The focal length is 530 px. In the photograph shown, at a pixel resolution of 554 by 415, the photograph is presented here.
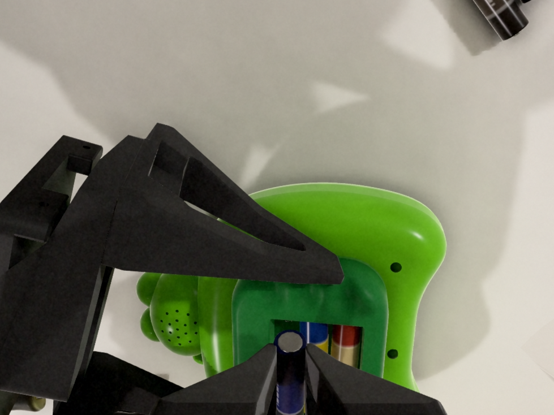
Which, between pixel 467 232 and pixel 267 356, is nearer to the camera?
pixel 267 356

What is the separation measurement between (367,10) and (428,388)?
6.90 inches

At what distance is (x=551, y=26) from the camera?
7.46 inches

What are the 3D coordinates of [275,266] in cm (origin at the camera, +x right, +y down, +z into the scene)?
(-0.1, 1.7, 15.7)

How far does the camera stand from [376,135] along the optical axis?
214mm

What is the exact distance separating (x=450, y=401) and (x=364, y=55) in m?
0.17

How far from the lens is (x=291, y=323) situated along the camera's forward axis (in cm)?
19.9

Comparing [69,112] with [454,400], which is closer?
[69,112]

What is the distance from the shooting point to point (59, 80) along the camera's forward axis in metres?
0.23

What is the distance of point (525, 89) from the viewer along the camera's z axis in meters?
0.20

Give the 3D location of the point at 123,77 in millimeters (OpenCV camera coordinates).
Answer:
(-65, -55, 222)

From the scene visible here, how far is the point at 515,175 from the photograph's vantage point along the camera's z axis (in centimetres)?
21.0

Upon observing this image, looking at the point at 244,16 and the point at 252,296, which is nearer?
the point at 252,296

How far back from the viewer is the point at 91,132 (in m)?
0.23

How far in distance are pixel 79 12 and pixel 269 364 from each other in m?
0.17

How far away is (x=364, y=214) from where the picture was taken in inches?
7.39

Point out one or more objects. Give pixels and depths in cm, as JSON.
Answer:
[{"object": "battery", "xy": [490, 0], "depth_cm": 18.0}]

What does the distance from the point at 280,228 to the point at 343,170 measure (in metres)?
0.06
